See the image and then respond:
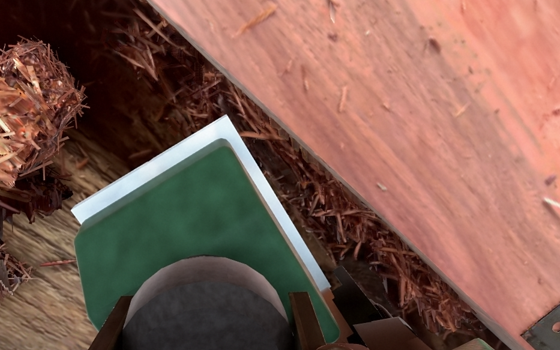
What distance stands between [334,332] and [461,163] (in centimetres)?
18.4

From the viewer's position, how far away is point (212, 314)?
0.125m

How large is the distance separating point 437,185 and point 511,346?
0.664 ft

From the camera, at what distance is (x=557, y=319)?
0.365m

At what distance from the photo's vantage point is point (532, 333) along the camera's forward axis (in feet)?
1.201

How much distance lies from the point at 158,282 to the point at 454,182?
0.245 metres

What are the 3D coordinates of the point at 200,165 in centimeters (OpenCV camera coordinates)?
(-3.3, -0.4, 18.7)

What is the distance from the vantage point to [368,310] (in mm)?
196

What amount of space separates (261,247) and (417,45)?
0.186m

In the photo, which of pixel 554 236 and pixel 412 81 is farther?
pixel 554 236

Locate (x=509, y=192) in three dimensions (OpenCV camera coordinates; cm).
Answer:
(15.7, 1.2, 33.0)

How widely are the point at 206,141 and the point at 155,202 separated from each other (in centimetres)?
4.1

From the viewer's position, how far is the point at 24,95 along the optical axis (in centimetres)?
25.4

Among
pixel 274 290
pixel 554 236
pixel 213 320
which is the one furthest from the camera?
pixel 554 236

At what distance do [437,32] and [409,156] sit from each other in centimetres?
8.0

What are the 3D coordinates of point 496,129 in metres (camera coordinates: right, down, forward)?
(0.142, -0.030, 0.314)

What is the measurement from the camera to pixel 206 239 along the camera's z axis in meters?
0.168

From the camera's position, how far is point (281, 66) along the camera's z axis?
0.930ft

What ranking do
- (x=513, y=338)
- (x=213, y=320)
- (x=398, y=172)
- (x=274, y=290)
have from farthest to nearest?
(x=513, y=338) → (x=398, y=172) → (x=274, y=290) → (x=213, y=320)

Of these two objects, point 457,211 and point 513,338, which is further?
point 513,338

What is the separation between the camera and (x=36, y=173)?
0.324 m

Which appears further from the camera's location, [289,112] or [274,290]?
[289,112]

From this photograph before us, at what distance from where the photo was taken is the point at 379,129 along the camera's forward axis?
304mm
